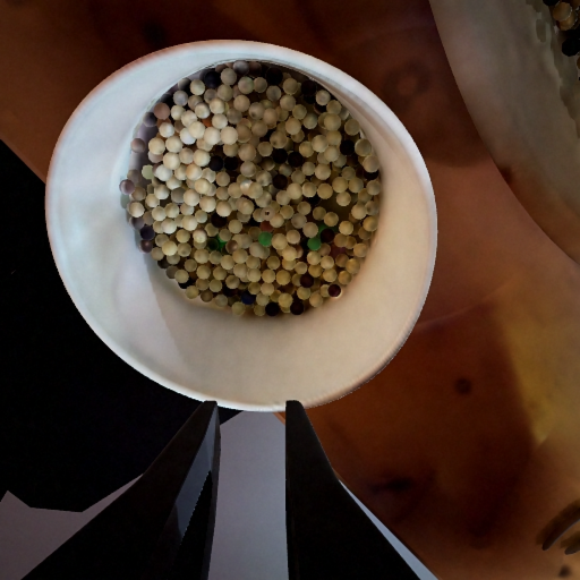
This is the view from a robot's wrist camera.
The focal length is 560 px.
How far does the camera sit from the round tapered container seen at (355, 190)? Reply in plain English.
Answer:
The depth of the round tapered container seen at (355, 190) is 21.2 centimetres.
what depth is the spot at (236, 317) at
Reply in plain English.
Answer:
The spot at (236, 317) sits 23.4 centimetres from the camera.
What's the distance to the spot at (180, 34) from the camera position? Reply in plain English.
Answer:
The spot at (180, 34) is at a depth of 21.1 centimetres.
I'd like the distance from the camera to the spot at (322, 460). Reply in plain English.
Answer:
The spot at (322, 460) has a depth from the camera of 9.4 centimetres.
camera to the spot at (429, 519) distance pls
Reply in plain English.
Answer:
Looking through the camera, the spot at (429, 519) is about 32.2 centimetres away.
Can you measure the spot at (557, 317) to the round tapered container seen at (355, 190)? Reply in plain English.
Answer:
In the real scene, the spot at (557, 317) and the round tapered container seen at (355, 190) are separated by 12.6 centimetres, point to point.
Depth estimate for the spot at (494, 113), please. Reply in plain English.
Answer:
The camera sees the spot at (494, 113) at a depth of 17.3 centimetres.
